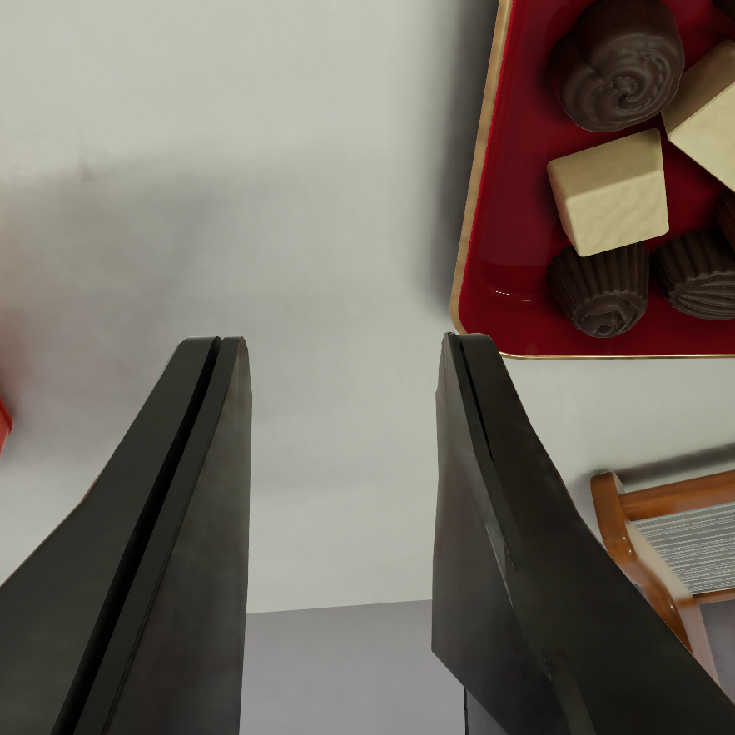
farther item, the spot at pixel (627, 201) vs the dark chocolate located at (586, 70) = The spot at pixel (627, 201).
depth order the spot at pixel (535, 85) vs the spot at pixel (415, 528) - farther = The spot at pixel (415, 528).
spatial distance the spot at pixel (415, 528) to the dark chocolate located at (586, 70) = 30.5 cm.
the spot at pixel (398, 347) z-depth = 25.9 cm.
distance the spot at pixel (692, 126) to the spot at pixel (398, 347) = 12.8 cm.
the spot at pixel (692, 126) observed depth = 15.9 cm.
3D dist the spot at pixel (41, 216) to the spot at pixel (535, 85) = 14.0 cm.
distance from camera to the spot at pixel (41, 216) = 20.2 cm.
